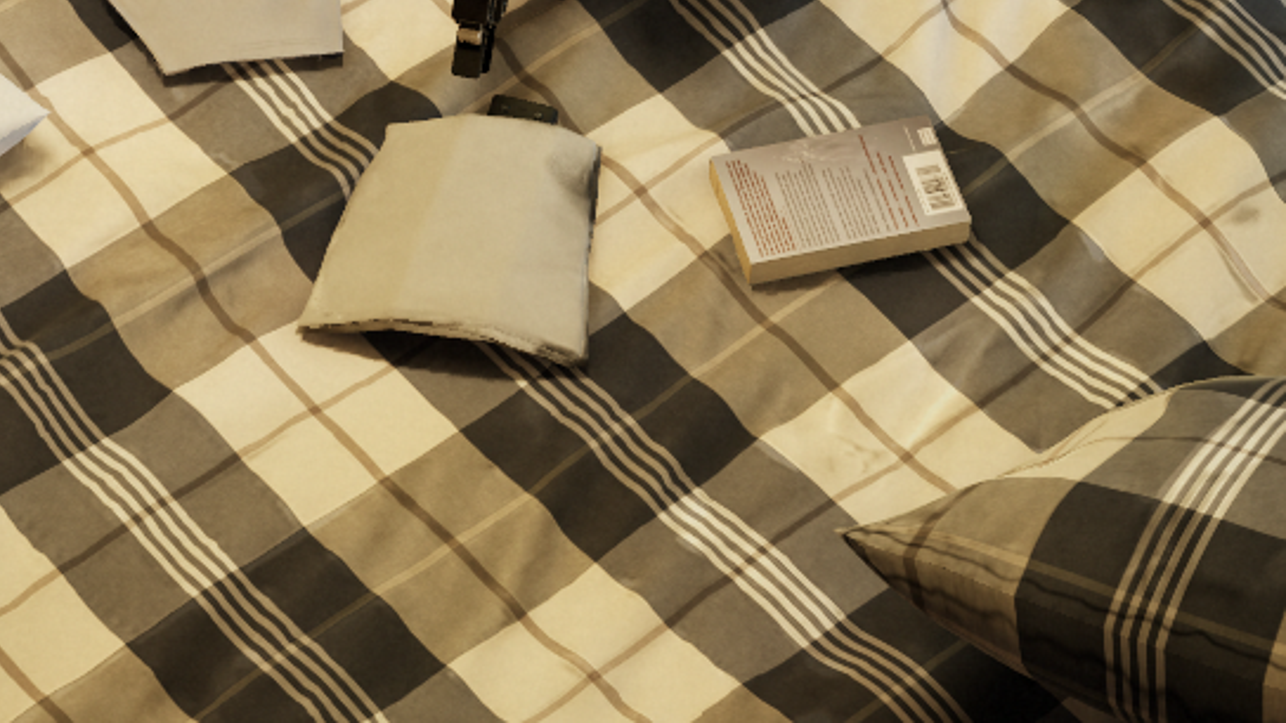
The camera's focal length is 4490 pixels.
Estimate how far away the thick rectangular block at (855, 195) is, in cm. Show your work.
Actual size ≈ 17.4 cm
Opposite edges: (725, 221), (952, 176)
Size in pixels = √((952 − 725)² + (221 − 176)²) = 231 px
Depth = focal length × actual size ÷ size in pixels = 4490 × 17.4 ÷ 231 = 338.2 cm
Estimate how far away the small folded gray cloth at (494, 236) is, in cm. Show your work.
Actual size ≈ 18.7 cm
Opposite edges: (340, 218), (590, 248)
Size in pixels = √((590 − 340)² + (248 − 218)²) = 252 px
Depth = focal length × actual size ÷ size in pixels = 4490 × 18.7 ÷ 252 = 333.2 cm
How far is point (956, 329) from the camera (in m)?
3.316
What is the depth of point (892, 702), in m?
3.067
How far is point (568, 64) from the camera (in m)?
3.459
